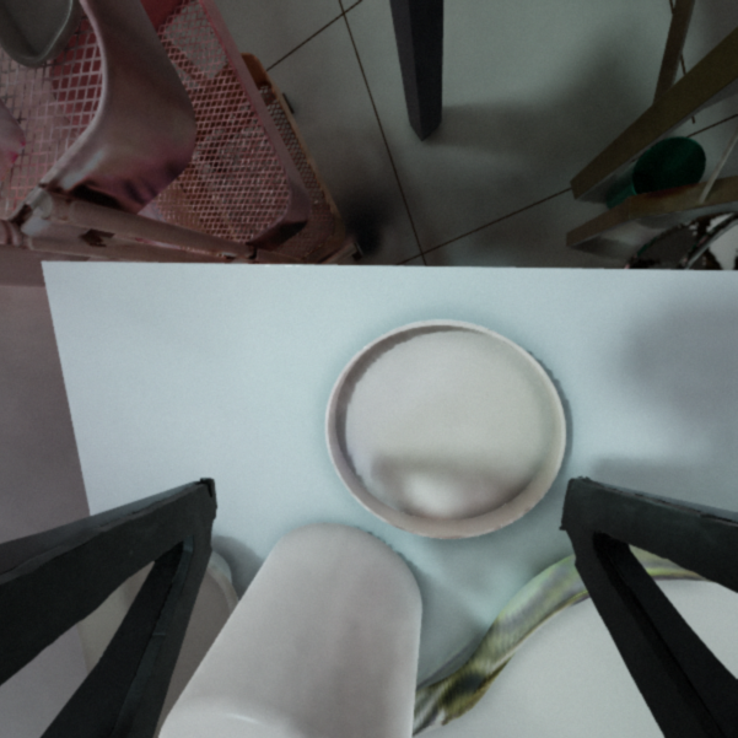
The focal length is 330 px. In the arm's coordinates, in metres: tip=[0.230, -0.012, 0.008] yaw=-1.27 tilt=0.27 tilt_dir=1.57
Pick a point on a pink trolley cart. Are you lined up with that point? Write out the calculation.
Pink trolley cart: pixel (160, 120)
Going straight down, the gripper lands at: (406, 425)
Error right in the picture ≈ -0.217 m
Error up in the picture ≈ 0.190 m
Picture right, in the arm's axes = (cos(yaw), sin(yaw)) = (cos(-1.27), sin(-1.27)) = (0.296, -0.955)
Picture up, in the arm's axes = (-sin(yaw), cos(yaw)) = (0.955, 0.296)
Move = error right · picture right + error up · picture up = -0.217 · (0.296, -0.955) + 0.190 · (0.955, 0.296) = (0.117, 0.263) m
Target = tip + move = (0.230, -0.012) + (0.117, 0.263) = (0.347, 0.251) m
Length of the move = √(0.117² + 0.263²) = 0.288 m
Lined up (within 0.02 m)? 0.288 ≥ 0.02, so no
